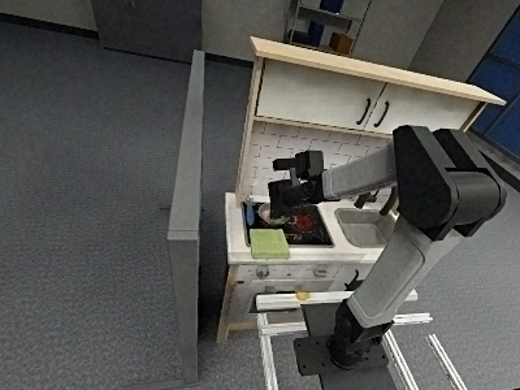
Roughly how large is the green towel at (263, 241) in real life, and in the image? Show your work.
Physical span ~ 10.0 cm
Opposite edges: (251, 241), (285, 241)
Span in the image = 285 - 251 = 34 px
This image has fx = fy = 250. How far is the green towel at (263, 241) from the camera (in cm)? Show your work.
Distance = focal length * physical span / span in the image = 250 * 10.0 / 34 = 73.5 cm
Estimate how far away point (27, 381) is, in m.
0.901
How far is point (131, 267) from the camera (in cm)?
128.8
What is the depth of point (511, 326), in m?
1.519
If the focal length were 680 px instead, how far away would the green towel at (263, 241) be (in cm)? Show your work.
Distance = focal length * physical span / span in the image = 680 * 10.0 / 34 = 200.0 cm
